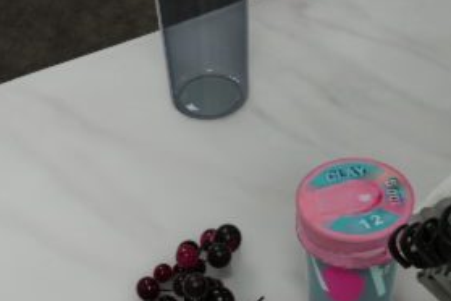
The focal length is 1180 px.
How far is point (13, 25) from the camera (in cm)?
230.4
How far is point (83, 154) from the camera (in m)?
0.98
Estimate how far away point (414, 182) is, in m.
0.92
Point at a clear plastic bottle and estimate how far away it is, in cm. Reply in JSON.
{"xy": [212, 18], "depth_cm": 90.2}
